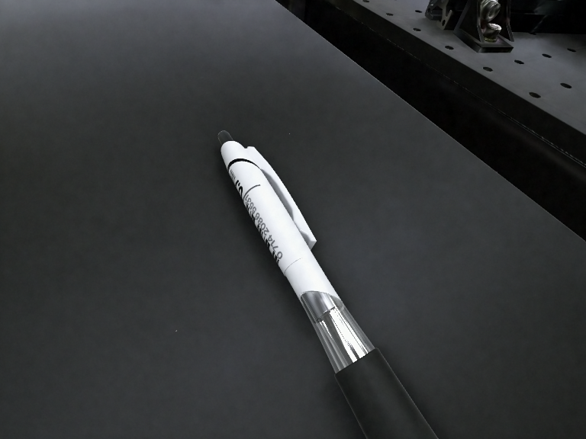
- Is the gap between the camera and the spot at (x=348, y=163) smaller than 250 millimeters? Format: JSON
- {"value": true}
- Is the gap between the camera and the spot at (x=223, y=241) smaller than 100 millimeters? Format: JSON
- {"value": true}
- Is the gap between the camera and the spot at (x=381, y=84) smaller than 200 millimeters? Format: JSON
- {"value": true}
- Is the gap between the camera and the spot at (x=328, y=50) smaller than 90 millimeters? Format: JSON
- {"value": false}
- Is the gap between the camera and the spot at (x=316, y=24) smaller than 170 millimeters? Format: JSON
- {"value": false}
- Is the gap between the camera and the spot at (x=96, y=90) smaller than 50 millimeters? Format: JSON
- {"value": false}
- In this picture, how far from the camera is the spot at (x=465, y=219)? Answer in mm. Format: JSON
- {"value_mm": 89}
